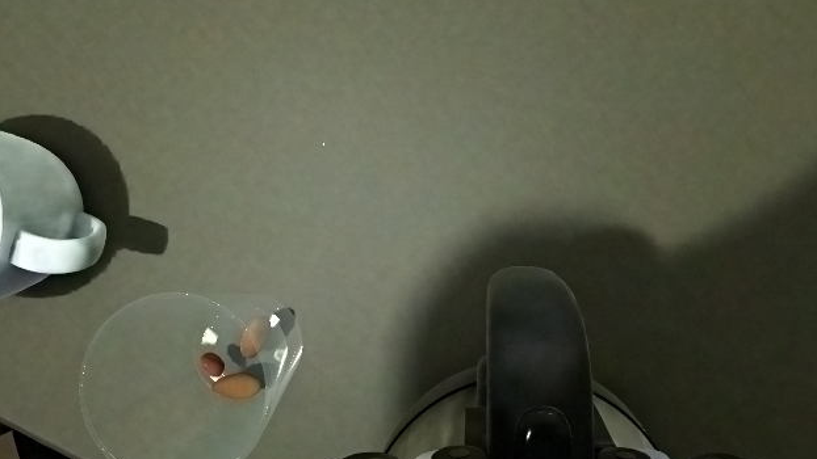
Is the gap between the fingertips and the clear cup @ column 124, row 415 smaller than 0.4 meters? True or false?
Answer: True.
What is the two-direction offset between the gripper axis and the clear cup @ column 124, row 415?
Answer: Left 0.160 meters / down 0.019 meters.
